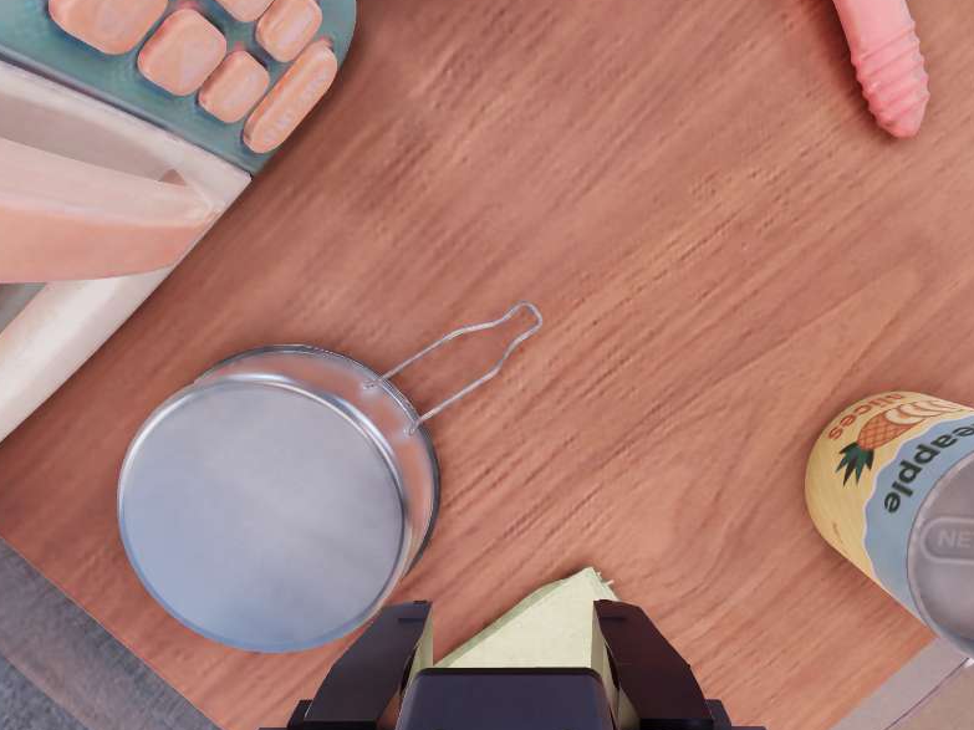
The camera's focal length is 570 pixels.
offset to the silver metal pan @ 270,549, gripper frame: Left 7.3 cm, then up 1.1 cm, then forward 2.3 cm
in-hand camera vertical offset from the gripper axis to point 620,62: Up 16.3 cm
forward reach from the fingertips to point 468,480: 5.7 cm
point 620,62 along-axis distance ahead of gripper: 5.7 cm
